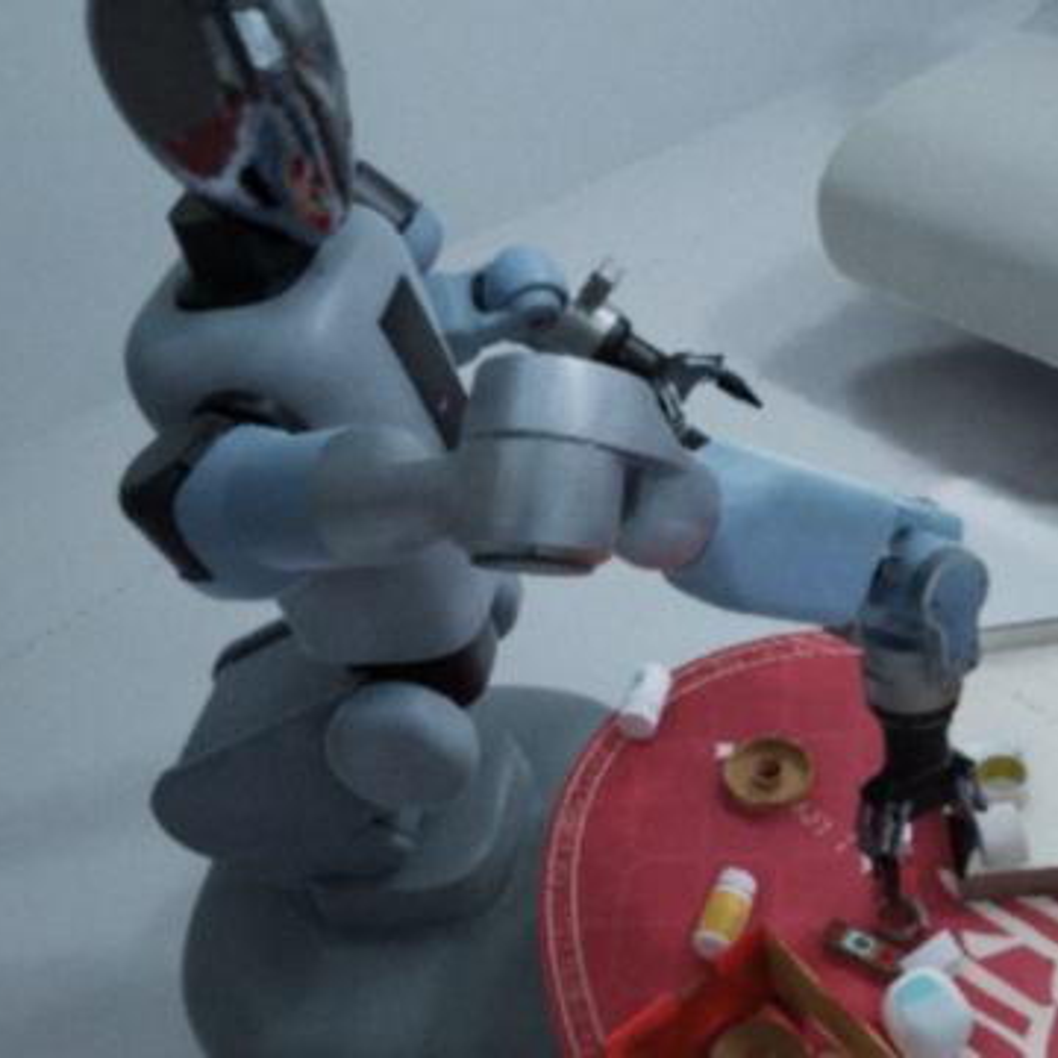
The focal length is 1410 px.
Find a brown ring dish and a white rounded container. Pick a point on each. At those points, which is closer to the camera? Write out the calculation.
Brown ring dish: pixel (739, 789), depth ≈ 135.0 cm
White rounded container: pixel (921, 1009), depth ≈ 108.1 cm
Comparison: 108.1 < 135.0
Closer to the camera: white rounded container
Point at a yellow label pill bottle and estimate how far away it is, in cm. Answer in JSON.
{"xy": [727, 891], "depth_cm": 122.1}
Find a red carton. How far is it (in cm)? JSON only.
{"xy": [730, 994], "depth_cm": 114.0}
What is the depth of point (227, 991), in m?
1.518
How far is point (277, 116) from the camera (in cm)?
98.9
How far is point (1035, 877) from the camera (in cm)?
117.4
